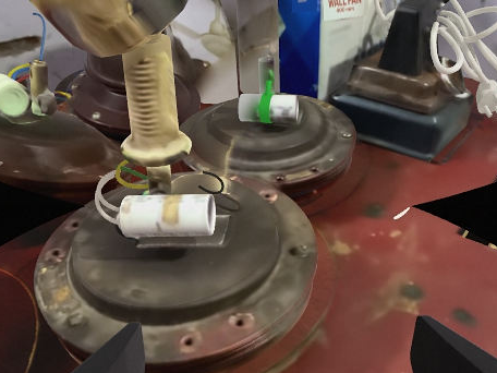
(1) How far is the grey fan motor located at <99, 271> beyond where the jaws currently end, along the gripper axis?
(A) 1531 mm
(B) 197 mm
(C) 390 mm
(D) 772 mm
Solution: (B) 197 mm
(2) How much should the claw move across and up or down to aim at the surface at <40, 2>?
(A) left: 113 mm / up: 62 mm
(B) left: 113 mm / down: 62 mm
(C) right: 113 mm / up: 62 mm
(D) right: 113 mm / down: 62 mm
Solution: (A) left: 113 mm / up: 62 mm
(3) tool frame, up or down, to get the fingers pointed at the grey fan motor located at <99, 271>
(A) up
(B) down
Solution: (B) down
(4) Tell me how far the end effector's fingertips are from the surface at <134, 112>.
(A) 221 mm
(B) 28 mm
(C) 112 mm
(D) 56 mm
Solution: (A) 221 mm
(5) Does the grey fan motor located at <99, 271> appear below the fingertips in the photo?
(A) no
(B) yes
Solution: (A) no
